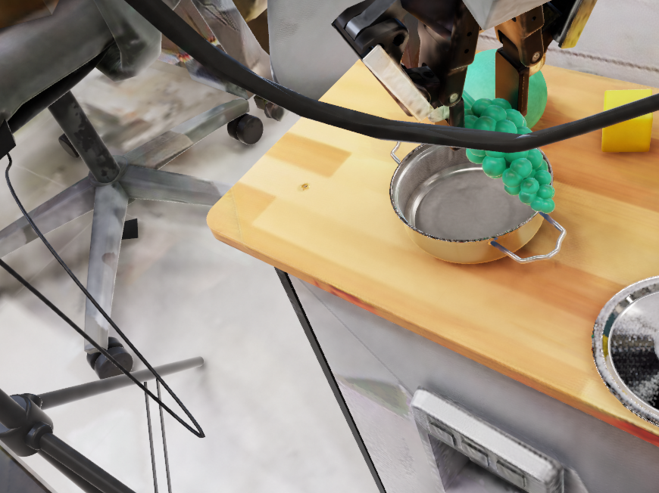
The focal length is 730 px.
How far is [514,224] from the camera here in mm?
454

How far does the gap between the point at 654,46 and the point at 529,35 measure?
189mm

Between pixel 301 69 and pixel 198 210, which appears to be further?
pixel 198 210

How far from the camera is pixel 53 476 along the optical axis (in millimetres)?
1100

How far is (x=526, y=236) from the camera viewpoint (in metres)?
0.432

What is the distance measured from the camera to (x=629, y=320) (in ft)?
1.281

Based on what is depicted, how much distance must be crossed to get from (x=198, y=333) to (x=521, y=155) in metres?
0.924

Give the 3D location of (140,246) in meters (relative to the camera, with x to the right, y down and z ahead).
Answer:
(-0.362, -0.001, 1.395)

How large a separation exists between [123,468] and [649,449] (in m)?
0.866

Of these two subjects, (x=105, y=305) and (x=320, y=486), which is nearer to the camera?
(x=320, y=486)

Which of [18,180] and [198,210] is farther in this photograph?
[18,180]

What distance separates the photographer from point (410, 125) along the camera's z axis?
0.174 metres

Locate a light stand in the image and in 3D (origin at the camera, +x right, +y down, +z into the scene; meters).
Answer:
(18,424), at (-0.276, 0.159, 0.650)

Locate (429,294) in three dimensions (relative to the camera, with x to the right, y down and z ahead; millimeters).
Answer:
(60, 29, 436)

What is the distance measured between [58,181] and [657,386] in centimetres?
146.4

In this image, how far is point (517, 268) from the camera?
0.433 m

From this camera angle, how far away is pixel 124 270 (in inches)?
53.59

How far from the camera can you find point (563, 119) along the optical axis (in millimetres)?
508
